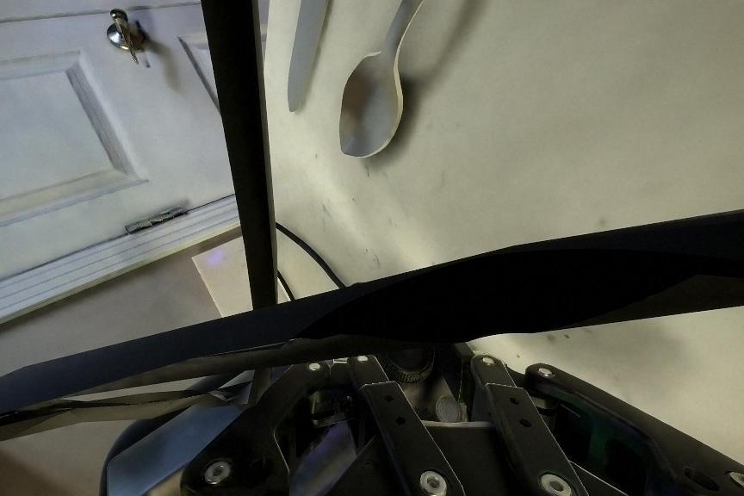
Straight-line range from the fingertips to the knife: 6.9 inches.
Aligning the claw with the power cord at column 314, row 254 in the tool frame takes 2.5 inches left and 0.6 inches up.
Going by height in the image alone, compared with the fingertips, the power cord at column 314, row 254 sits higher.
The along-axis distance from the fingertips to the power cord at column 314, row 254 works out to 6.4 inches.
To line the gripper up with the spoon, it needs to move 0.8 inches left.
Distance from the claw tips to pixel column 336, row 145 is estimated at 5.1 inches.
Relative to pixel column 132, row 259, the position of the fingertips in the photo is lower.
